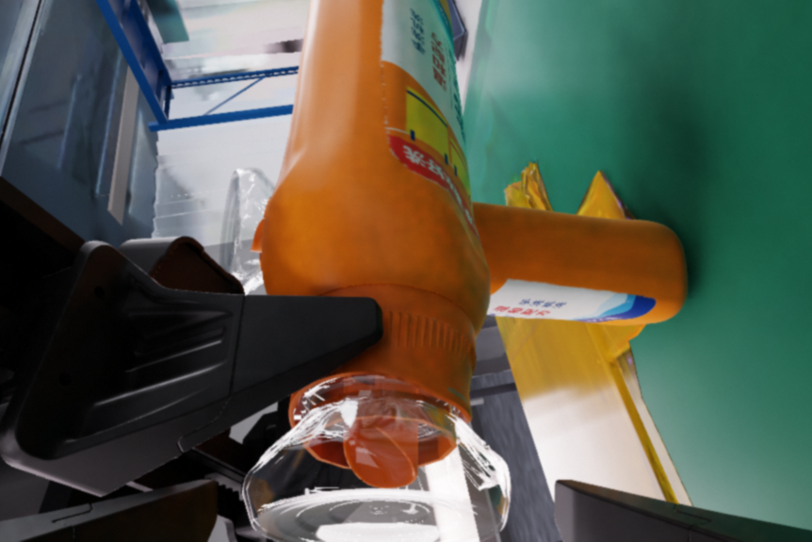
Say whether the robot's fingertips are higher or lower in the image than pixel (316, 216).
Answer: The robot's fingertips are lower in the image.
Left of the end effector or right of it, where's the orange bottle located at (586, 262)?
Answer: Right, judging by the image.
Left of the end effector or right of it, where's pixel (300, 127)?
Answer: Left, judging by the image.
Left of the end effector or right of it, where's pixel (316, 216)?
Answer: Left, judging by the image.
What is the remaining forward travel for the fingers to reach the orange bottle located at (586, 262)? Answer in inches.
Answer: Close to 6.6 inches.
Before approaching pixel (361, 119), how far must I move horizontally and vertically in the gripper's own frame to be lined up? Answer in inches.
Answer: It's 0.3 inches left and 4.0 inches up.
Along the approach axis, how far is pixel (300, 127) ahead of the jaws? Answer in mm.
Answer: Approximately 48 millimeters.
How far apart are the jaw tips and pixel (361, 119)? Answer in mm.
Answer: The gap is 108 millimeters.
